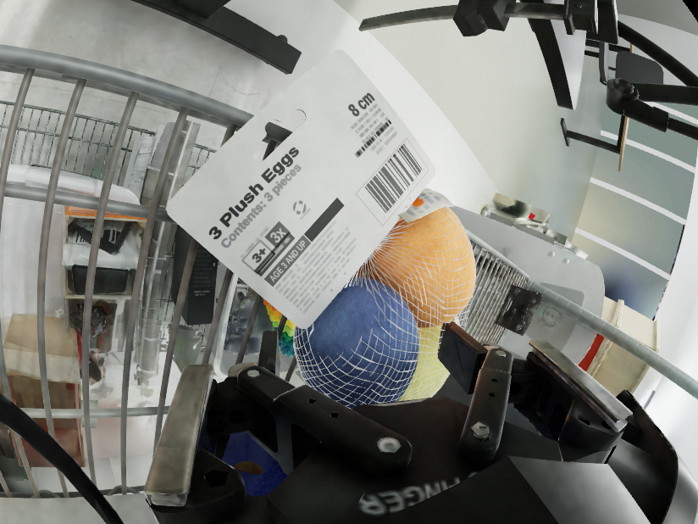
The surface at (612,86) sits 41.9 cm from the gripper's fingertips.
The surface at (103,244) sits 39.9 cm from the gripper's fingertips.
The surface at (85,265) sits 41.1 cm from the gripper's fingertips.
